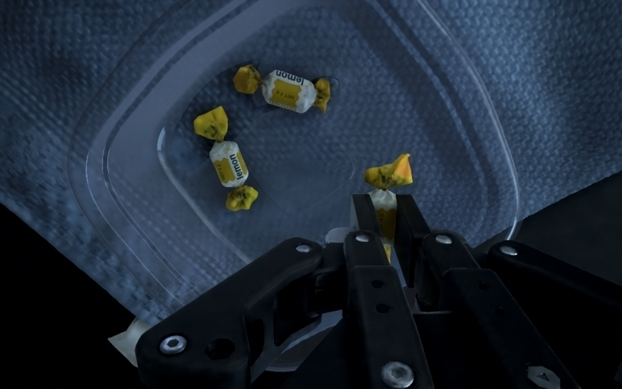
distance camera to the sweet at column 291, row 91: 19.6 cm
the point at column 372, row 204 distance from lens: 15.6 cm
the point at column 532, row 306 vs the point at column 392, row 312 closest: the point at column 392, row 312
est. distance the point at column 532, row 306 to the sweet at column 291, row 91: 13.5 cm
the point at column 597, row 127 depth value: 21.3 cm
